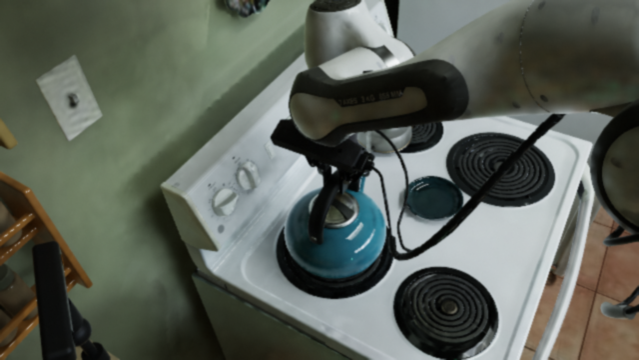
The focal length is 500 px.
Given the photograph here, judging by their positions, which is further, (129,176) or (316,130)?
(129,176)

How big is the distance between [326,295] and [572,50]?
2.290 ft

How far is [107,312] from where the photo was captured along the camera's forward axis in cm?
97.4

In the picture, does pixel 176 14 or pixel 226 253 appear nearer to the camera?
pixel 176 14

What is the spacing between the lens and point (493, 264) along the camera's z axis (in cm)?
100.9

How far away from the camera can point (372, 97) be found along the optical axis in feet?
1.693

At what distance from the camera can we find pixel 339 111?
562mm

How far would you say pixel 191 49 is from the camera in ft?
3.026

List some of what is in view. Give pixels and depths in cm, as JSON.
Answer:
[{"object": "white oven door handle", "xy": [568, 286], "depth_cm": 103.8}, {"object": "stove knob", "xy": [246, 182], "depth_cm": 94.1}, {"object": "teal stove top kettle", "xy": [341, 260], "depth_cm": 91.5}]

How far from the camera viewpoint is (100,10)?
729mm

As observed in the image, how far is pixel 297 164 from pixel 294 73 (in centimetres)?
22.7

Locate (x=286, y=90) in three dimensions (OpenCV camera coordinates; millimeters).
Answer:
(-69, -183, 1032)

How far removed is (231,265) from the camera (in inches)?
40.47

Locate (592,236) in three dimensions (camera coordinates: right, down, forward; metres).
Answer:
(1.148, 0.237, 2.117)

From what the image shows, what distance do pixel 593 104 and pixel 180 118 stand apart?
74.4cm

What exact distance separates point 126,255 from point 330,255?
1.293 ft

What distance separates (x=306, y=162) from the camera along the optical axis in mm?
1215

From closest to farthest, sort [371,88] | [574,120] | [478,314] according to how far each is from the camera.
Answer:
1. [371,88]
2. [478,314]
3. [574,120]
